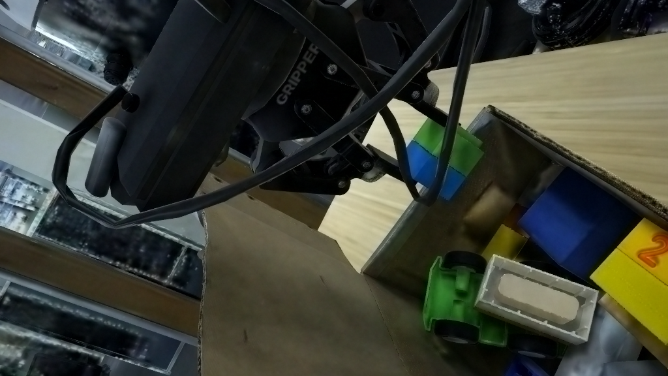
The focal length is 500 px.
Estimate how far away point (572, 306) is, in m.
0.298
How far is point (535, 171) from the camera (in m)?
0.383
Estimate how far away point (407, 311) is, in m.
0.375
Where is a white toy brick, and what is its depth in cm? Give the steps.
Position in the image: (511, 282)
Endpoints: (527, 330), (547, 272)
Apparent span = √((547 - 527)² + (330 - 272)²) = 61 px
Physical span ≈ 4.1 cm
Depth = focal length × physical span / apparent span = 500 × 4.1 / 61 = 33.6 cm
